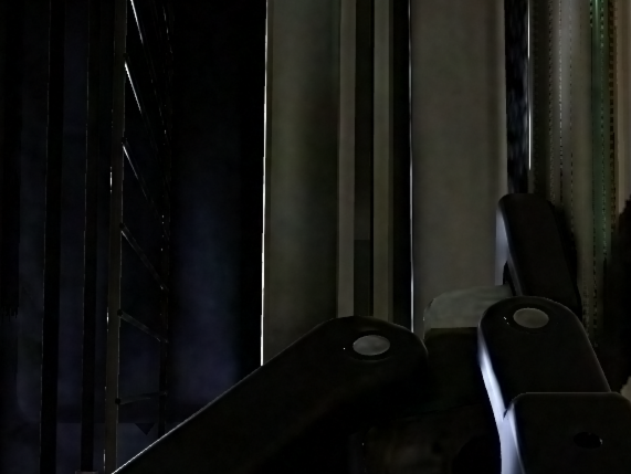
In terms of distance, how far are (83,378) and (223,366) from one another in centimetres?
9.4

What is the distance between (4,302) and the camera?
602mm

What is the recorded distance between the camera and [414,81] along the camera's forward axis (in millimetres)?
345

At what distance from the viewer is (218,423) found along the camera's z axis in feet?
0.35

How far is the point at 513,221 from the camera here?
153 mm

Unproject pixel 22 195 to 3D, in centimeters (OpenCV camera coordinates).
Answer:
(-16.0, -2.3, 61.0)

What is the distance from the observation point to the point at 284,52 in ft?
0.50

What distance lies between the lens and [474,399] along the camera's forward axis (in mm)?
120

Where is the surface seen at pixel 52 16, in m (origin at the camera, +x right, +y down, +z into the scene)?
(-0.104, -0.087, 0.441)

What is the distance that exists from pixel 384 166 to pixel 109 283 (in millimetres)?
93

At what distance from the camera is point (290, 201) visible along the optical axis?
15.0 centimetres

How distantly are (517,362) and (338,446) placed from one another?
0.071 feet

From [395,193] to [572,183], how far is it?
18.8cm

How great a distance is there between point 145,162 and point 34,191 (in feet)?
0.20

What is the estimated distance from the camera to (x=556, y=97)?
159 millimetres

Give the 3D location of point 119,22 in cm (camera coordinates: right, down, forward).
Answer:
(-6.1, -6.7, 35.0)

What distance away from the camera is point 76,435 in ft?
1.95
